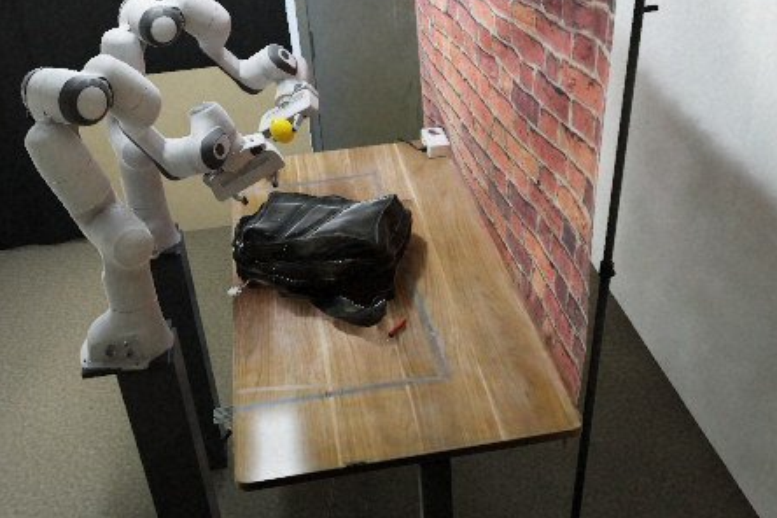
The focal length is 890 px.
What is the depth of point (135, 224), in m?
1.928
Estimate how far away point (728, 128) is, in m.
2.563
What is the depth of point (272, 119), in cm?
247.1
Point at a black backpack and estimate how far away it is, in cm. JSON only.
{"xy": [354, 256], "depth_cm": 220.5}
